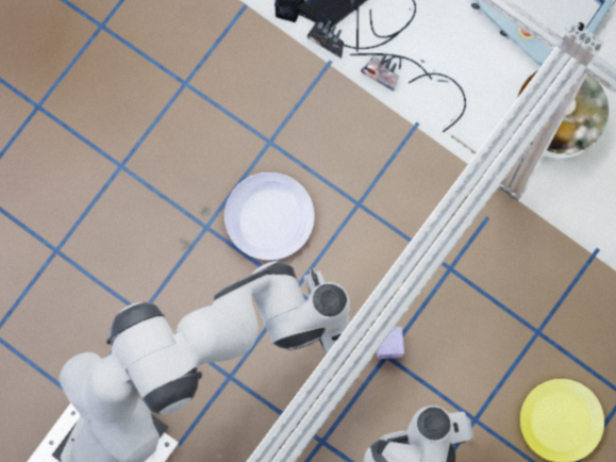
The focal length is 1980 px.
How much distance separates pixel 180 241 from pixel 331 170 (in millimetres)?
381

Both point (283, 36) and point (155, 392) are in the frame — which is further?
point (283, 36)

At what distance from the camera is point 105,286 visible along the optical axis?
4.462 m

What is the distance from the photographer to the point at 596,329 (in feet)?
14.631

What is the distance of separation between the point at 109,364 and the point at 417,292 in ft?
2.392

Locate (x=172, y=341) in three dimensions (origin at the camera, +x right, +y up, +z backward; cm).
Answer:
(-25.6, -20.8, -374.3)

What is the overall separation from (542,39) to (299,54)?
3.985ft

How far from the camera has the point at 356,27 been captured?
4.665m

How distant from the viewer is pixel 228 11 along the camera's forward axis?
4602 millimetres

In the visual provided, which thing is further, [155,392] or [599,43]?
[155,392]

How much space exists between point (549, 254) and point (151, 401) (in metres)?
1.177

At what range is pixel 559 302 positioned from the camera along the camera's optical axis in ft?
14.668

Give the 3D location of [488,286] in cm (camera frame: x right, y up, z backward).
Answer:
(40.9, -12.6, -447.6)

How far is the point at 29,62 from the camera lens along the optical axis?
456.9cm

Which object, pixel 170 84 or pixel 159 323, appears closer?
pixel 159 323

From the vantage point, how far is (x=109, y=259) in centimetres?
447.6

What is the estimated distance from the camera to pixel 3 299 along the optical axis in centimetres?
445.3
